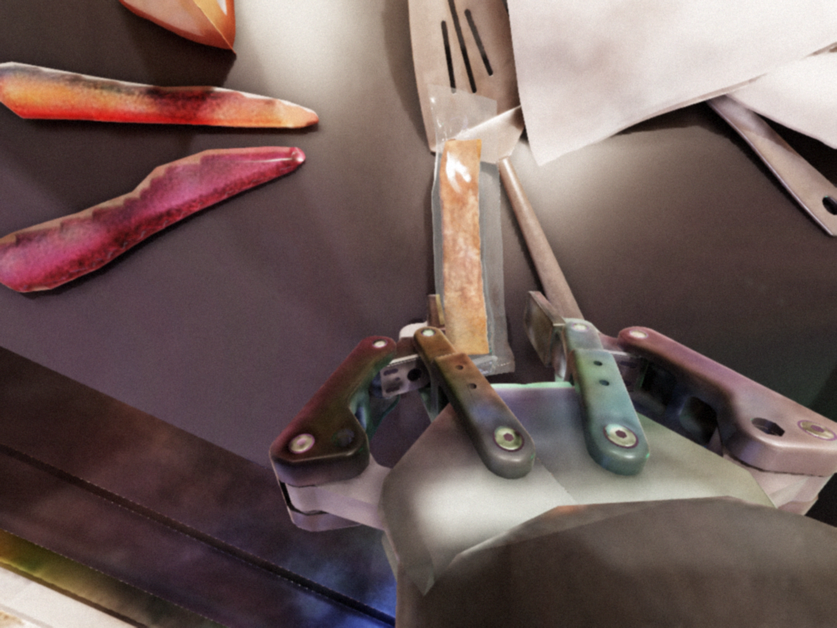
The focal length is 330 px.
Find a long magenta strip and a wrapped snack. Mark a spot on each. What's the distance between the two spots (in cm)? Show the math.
Long magenta strip: pixel (91, 236), depth ~ 17.9 cm
Wrapped snack: pixel (456, 155), depth ~ 16.1 cm
Offset across the image ~ 20.1 cm
Depth offset = 17.9 - 16.1 = 1.8 cm
Distance = sqrt(offset across the image**2 + depth offset**2) = sqrt(20.1**2 + 1.8**2) = 20.2 cm
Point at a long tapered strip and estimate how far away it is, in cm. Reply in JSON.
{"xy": [93, 92], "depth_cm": 17.4}
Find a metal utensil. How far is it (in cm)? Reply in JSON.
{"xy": [789, 169], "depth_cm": 18.0}
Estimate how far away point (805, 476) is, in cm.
7.5
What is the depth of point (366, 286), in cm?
18.9
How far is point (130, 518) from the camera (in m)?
0.517
